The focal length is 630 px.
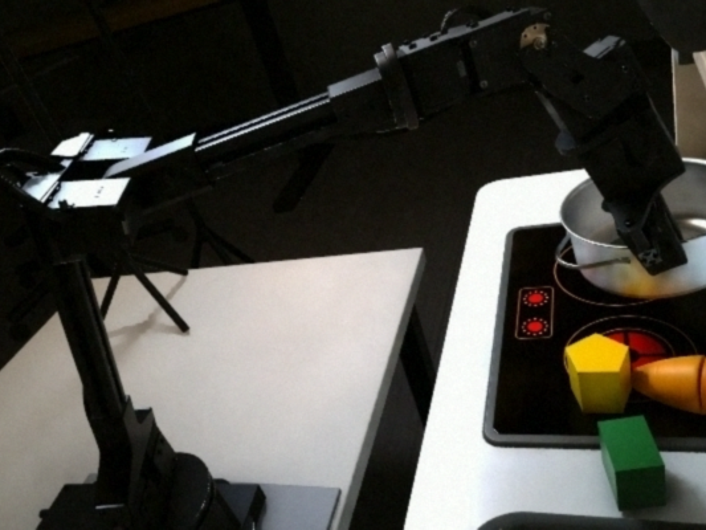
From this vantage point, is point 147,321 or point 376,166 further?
point 376,166

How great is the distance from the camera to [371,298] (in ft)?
2.754

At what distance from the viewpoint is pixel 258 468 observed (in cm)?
65.1

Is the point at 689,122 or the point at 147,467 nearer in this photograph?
the point at 147,467

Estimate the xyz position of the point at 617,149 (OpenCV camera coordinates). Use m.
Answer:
(0.150, -0.066, 0.355)

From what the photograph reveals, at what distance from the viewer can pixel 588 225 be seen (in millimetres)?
505

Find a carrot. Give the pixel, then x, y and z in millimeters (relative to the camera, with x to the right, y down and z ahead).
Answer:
(668,375), at (203, 71, 404)

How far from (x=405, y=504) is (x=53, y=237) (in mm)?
888

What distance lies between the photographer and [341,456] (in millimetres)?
632

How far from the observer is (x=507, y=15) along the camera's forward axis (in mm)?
333

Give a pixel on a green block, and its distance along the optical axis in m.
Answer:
(625, 439), 0.370 m

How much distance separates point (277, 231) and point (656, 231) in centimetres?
174.0

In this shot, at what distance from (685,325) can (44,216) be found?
444 millimetres

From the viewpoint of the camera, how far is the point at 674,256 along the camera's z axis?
0.391 metres

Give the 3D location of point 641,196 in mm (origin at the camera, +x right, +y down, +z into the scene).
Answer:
(165, -39, 359)

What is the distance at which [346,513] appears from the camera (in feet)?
1.923

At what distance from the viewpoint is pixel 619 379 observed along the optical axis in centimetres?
40.8

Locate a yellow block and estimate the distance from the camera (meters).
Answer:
(604,362), 0.414 meters

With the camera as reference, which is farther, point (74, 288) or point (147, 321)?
point (147, 321)

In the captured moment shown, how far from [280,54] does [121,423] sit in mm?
1898
